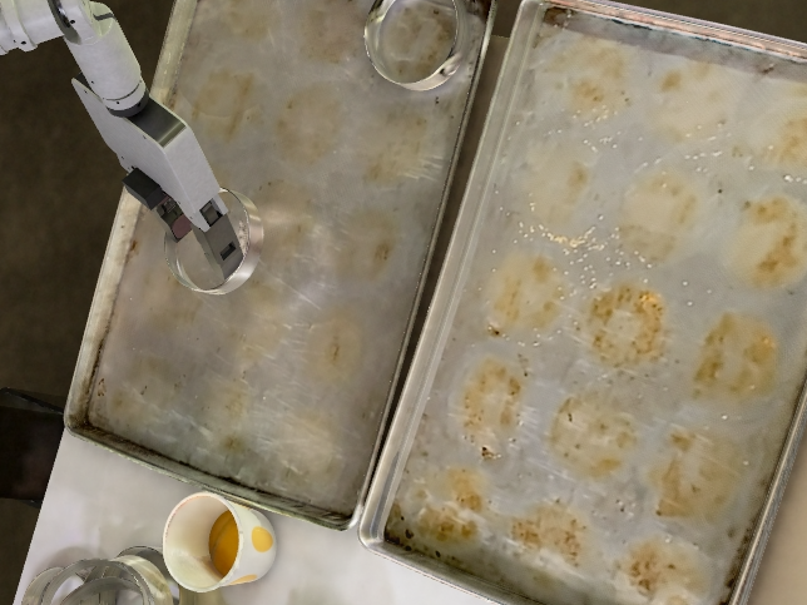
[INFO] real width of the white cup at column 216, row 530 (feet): 0.4
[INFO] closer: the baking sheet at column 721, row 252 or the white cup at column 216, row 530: baking sheet
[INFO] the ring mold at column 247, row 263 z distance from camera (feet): 6.8
